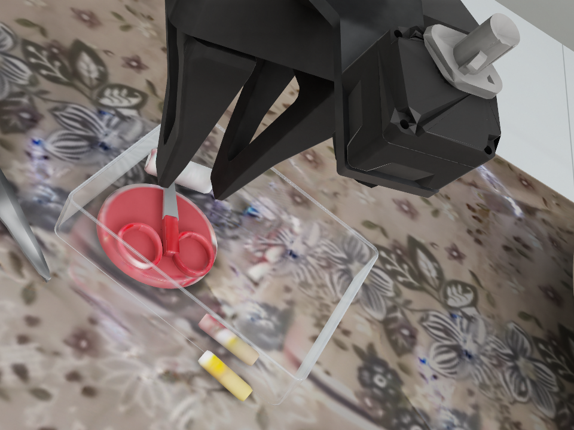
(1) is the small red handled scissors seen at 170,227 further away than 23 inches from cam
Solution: Nope.
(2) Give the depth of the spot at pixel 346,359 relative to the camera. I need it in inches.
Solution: Around 12.1 inches.
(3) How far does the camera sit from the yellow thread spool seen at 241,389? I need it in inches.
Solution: Around 10.5 inches.
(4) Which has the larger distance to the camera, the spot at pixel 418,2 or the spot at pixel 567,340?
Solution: The spot at pixel 567,340.
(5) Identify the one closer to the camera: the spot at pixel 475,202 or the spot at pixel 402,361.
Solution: The spot at pixel 402,361.
